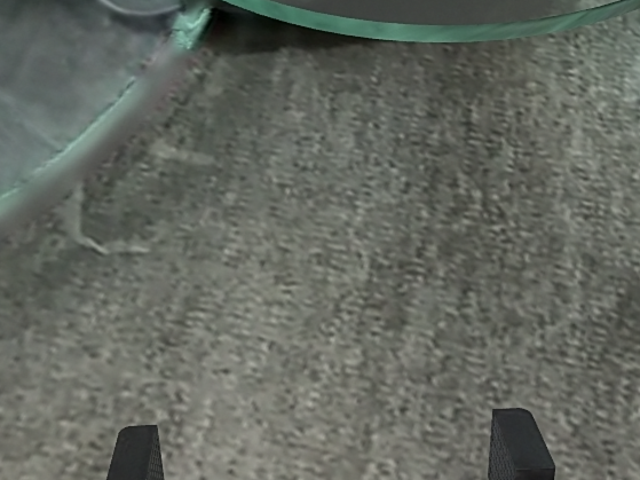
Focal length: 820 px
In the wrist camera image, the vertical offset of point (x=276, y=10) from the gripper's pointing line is 6.3 centimeters up.
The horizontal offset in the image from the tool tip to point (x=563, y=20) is 9.0 centimeters right.
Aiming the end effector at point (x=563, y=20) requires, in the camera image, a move up.
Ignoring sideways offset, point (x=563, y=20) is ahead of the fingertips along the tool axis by 14.4 centimeters.
